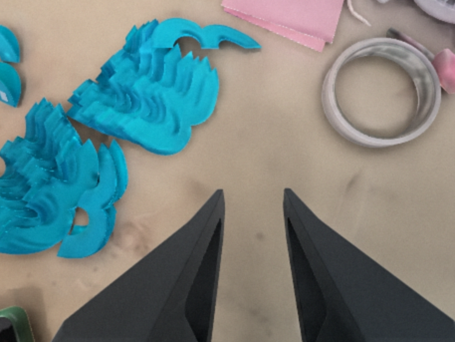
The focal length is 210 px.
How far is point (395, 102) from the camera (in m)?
0.19
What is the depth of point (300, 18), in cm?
19.9
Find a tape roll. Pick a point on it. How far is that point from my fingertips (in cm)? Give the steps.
Where the fingertips would meet: pixel (253, 197), depth ≈ 11.4 cm
Tape roll: pixel (401, 49), depth ≈ 17.8 cm
Ahead = object depth − fingertip depth = 17.8 − 11.4 = 6.4 cm
Right of the fingertips ≈ 12.7 cm
Down from the fingertips ≈ -11.3 cm
Distance = √(ahead² + right² + down²) = √(6.4² + 12.7² + (-11.3)²) = 18.2 cm
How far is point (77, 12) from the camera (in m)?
0.21
